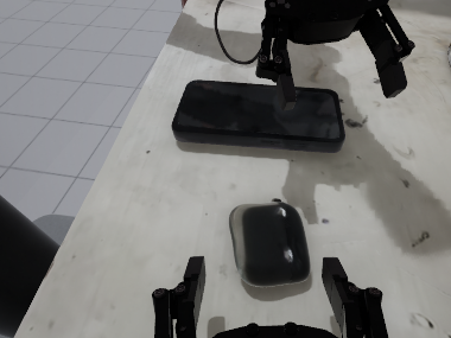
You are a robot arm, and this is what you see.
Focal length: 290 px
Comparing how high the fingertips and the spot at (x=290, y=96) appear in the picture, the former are lower.
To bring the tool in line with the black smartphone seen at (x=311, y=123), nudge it right.
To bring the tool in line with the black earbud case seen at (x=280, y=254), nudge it right.
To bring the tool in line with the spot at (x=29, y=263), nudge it left.
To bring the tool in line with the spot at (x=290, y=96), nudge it right.
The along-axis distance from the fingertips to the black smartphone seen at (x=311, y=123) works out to 0.130m.
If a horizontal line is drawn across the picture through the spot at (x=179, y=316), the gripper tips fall above it.
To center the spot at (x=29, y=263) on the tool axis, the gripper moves 0.273m left and 0.116m down.
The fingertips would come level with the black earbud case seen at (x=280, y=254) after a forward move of 0.019m.
